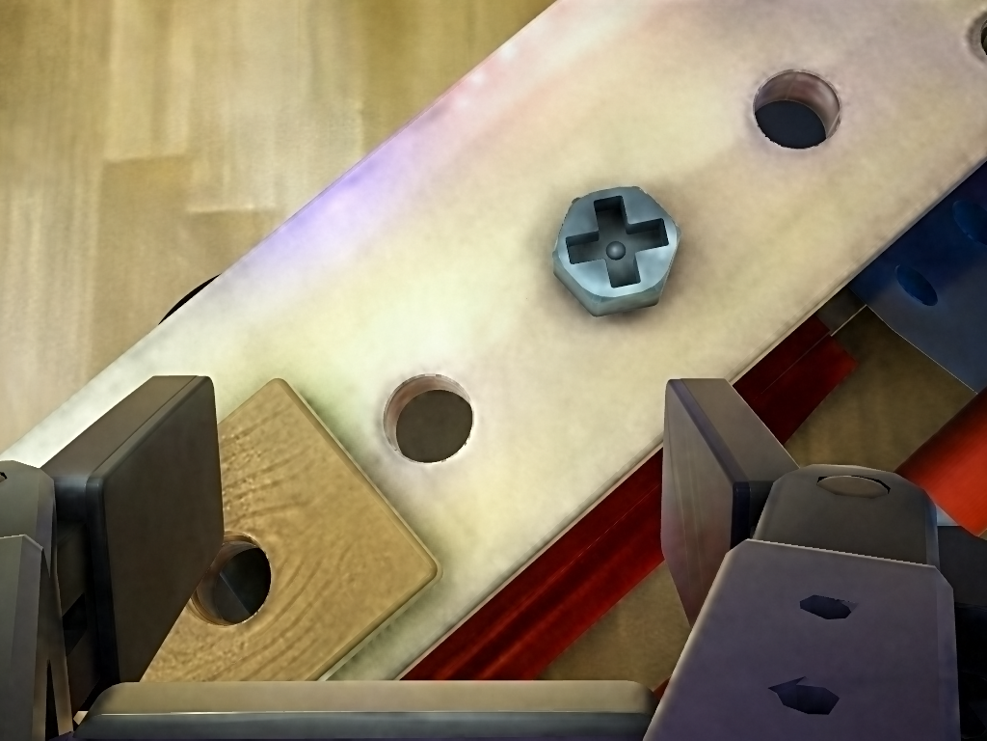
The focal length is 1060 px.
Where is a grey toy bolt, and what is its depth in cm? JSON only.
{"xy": [605, 270], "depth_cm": 16.4}
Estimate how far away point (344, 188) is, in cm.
18.1
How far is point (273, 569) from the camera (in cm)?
15.7
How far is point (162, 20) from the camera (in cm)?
33.0
